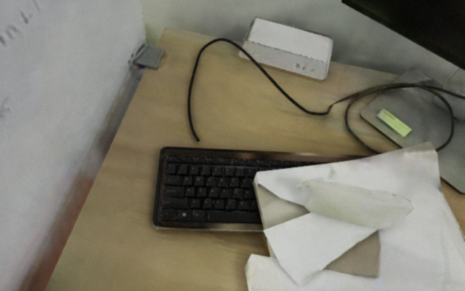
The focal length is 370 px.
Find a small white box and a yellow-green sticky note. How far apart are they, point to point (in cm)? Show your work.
Small white box: at (295, 41), depth ≈ 75.1 cm
Yellow-green sticky note: at (386, 118), depth ≈ 72.1 cm
Difference in the image plane ≈ 23.5 cm
Depth difference = 75.1 - 72.1 = 3.0 cm
Total distance = sqrt(difference in the image plane^2 + depth difference^2) = sqrt(23.5^2 + 3.0^2) = 23.7 cm
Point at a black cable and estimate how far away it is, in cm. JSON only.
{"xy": [216, 40], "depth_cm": 74.6}
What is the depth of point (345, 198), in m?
0.503
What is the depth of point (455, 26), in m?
0.555
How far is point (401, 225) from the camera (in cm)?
56.4
